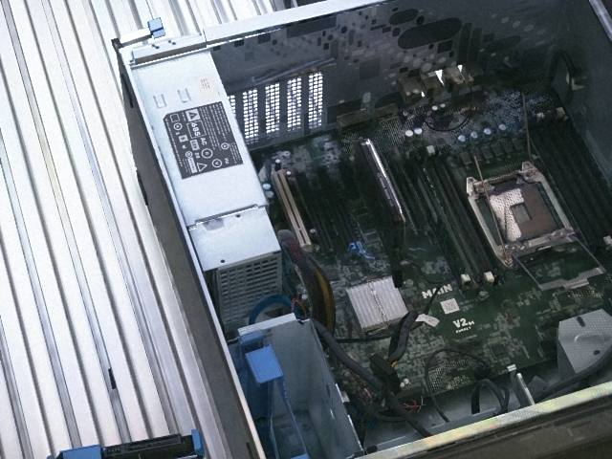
[request] does the camera sit more than 600 mm from the disk power plug at pixel (x=379, y=362)
Return a boolean.
[reply] true
[request] does the camera sit more than 2000 mm from the black cable at pixel (x=424, y=316)
Return a boolean.
[reply] false
[request] does the camera sit more than 540 mm from the surface at (x=140, y=205)
Return a boolean.
[reply] true
[request] does the camera sit more than 600 mm from the surface at (x=532, y=178)
Return a boolean.
[reply] true
